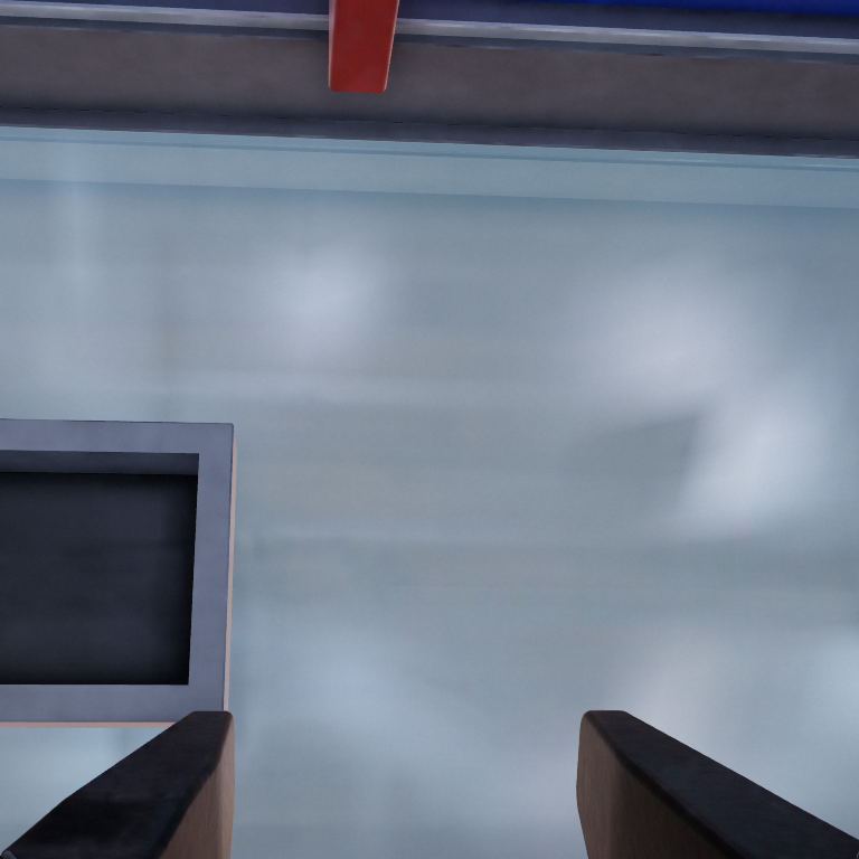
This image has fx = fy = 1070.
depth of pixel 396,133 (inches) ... 8
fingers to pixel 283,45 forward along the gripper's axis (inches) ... 4
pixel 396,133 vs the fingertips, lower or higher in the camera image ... higher
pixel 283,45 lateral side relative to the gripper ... left
